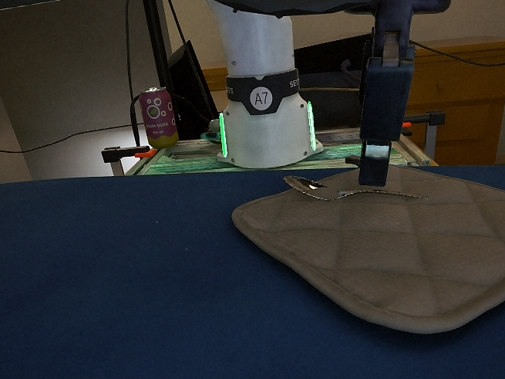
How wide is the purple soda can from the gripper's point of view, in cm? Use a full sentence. Side to side, the width of the purple soda can is about 6.2 cm.
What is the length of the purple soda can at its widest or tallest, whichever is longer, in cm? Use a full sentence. Based on the photo, the length of the purple soda can is estimated at 12.2 cm.
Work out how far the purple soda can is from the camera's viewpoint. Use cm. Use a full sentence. The purple soda can lies at roughly 74.5 cm from the camera.
